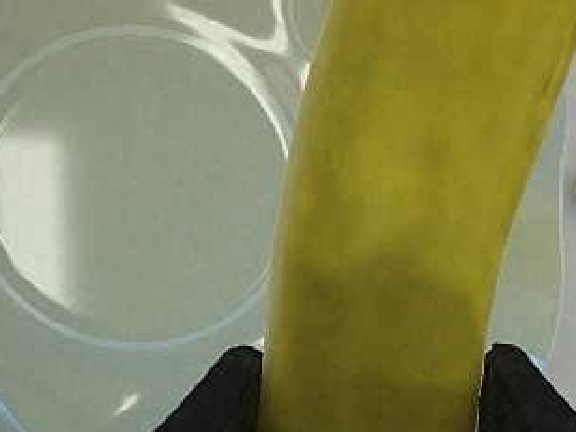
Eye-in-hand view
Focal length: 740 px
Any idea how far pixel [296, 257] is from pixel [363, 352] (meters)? I get 0.015 metres.
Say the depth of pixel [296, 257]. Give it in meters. It's about 0.094 metres away.
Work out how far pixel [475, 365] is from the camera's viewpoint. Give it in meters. Estimated at 0.094 metres.
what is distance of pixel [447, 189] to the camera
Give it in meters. About 0.087 metres.
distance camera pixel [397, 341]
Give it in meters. 0.090 metres from the camera.
